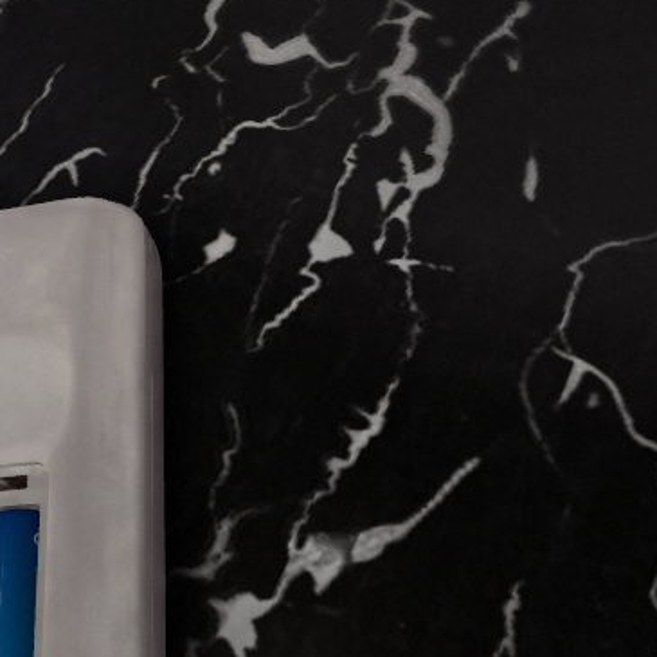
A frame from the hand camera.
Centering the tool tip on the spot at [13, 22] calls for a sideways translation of 81 mm left.
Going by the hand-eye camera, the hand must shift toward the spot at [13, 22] up.
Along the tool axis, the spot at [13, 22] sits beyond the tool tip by 159 mm.
